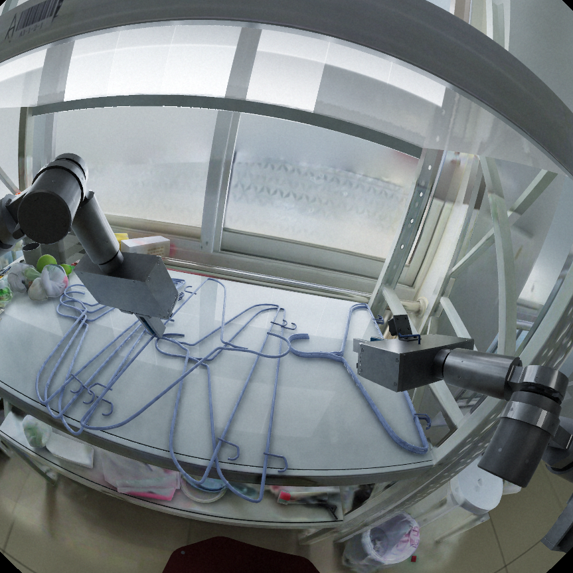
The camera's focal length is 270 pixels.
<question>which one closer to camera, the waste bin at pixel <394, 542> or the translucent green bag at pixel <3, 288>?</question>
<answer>the translucent green bag</answer>
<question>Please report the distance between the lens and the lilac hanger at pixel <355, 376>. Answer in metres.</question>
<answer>roughly 0.486 m</answer>
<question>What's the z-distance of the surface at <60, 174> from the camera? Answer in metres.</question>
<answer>roughly 0.164 m</answer>
